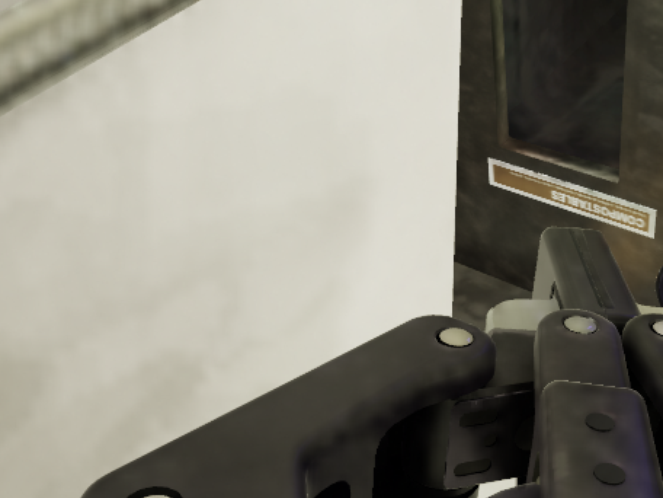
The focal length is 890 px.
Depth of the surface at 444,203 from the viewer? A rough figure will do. around 25 cm
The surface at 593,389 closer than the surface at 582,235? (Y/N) Y
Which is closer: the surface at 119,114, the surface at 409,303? the surface at 119,114
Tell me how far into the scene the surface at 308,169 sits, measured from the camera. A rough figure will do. around 19 cm
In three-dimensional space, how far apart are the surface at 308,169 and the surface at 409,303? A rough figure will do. around 8 cm
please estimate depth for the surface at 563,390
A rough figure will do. around 10 cm
